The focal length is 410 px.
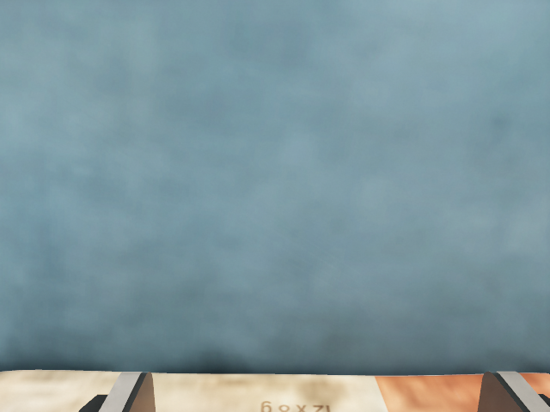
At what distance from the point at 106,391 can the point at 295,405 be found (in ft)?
0.215

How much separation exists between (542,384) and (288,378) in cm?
9.1

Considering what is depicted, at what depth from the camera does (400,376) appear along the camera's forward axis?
15.4 cm

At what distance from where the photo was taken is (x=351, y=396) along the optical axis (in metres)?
0.142

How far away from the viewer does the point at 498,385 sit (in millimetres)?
99

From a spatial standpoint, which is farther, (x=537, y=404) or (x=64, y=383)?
(x=64, y=383)

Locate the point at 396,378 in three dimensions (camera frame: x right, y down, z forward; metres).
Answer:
(0.045, 0.064, 0.153)

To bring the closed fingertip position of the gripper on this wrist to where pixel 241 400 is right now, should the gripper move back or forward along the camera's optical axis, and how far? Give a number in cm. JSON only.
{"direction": "forward", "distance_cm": 2.6}

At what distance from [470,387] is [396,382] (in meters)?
0.026

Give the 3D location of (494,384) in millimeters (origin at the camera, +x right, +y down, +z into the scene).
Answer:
(54, 44, 100)

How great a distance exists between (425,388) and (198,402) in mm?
80

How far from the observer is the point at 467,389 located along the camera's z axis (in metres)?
0.146

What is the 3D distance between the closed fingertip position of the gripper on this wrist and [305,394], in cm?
3.4

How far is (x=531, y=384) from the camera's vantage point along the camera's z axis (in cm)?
14.7

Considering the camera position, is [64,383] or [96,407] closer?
[96,407]

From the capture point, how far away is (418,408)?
0.137m

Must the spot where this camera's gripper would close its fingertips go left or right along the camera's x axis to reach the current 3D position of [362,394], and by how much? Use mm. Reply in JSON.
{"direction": "right", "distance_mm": 19}

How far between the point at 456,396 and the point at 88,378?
13.1 cm

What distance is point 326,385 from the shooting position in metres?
0.148

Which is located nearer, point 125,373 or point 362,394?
point 125,373

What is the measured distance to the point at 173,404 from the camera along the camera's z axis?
0.137 m

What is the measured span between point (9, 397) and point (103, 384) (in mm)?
30

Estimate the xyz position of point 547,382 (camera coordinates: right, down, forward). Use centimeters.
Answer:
(9.9, 6.4, 14.8)

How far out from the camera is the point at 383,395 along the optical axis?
14.3cm

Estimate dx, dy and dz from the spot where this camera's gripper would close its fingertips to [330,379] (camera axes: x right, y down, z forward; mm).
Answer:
(9, 15, 38)
